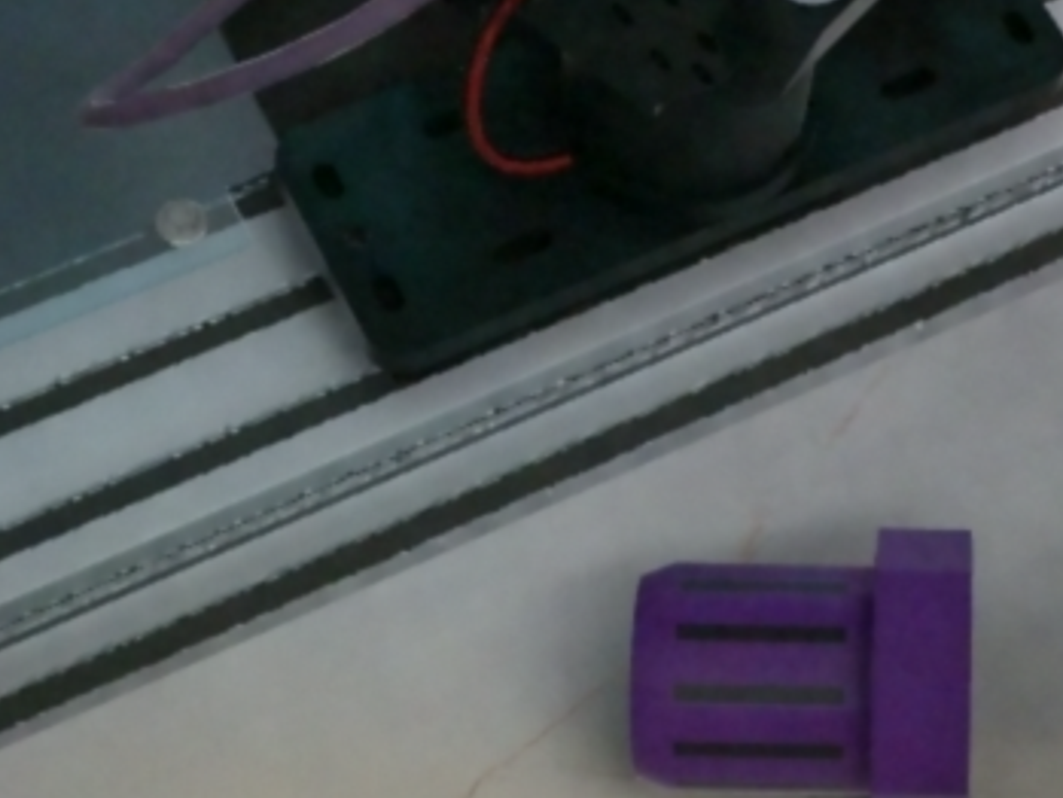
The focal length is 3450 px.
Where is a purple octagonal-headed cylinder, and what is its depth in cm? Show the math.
Location: (772, 699)
Opposite edges: (630, 678), (971, 682)
Size in pixels = √((971 - 630)² + (682 - 678)²) = 341 px
Physical size ≈ 7.6 cm
Depth = focal length × physical size / size in pixels = 3450 × 7.6 / 341 = 76.9 cm
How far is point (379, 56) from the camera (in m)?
0.89
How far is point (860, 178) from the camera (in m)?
0.88
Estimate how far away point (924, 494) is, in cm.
85.1
